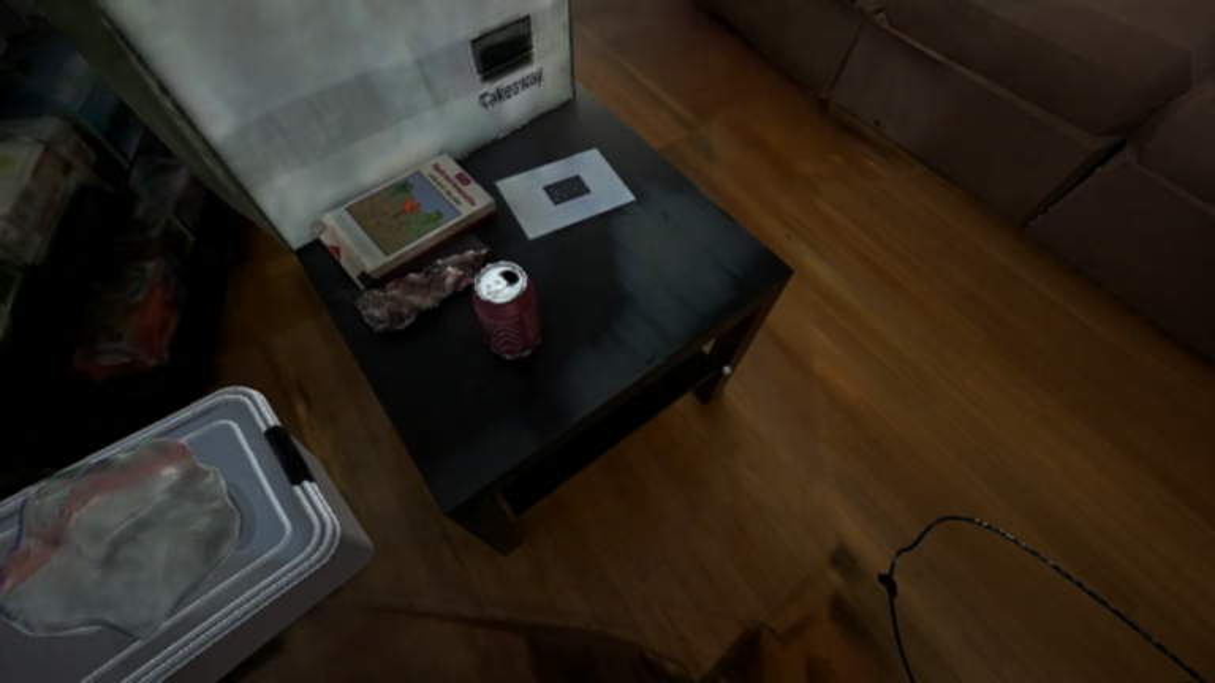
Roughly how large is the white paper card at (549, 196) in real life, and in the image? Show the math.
True size: about 17.7 cm
Edge pixels: (512, 211), (615, 172)
Size in the image = sqrt((615 - 512)^2 + (211 - 172)^2) = 110 px
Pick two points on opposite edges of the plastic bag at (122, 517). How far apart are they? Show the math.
True size: about 21.8 cm
Edge pixels: (117, 633), (125, 453)
Size in the image = sqrt((125 - 117)^2 + (633 - 453)^2) = 180 px
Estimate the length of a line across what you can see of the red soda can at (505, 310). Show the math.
True size: about 6.1 cm
Edge pixels: (479, 315), (535, 305)
Size in the image = sqrt((535 - 479)^2 + (315 - 305)^2) = 57 px
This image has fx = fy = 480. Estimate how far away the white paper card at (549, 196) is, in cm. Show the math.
Distance from the camera = focal length * true size / size in the image = 480 * 17.7 / 110 = 77.2 cm
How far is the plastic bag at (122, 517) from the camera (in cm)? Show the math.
Distance from the camera = focal length * true size / size in the image = 480 * 21.8 / 180 = 58.1 cm
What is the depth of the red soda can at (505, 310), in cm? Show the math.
Distance from the camera = focal length * true size / size in the image = 480 * 6.1 / 57 = 51.4 cm
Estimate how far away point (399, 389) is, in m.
0.58
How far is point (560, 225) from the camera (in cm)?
71.2
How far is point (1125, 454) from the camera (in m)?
1.05
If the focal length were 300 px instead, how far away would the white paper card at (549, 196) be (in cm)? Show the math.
Distance from the camera = focal length * true size / size in the image = 300 * 17.7 / 110 = 48.3 cm
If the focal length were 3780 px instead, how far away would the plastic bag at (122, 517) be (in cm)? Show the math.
Distance from the camera = focal length * true size / size in the image = 3780 * 21.8 / 180 = 457.8 cm
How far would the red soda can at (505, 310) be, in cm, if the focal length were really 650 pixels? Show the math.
Distance from the camera = focal length * true size / size in the image = 650 * 6.1 / 57 = 69.6 cm
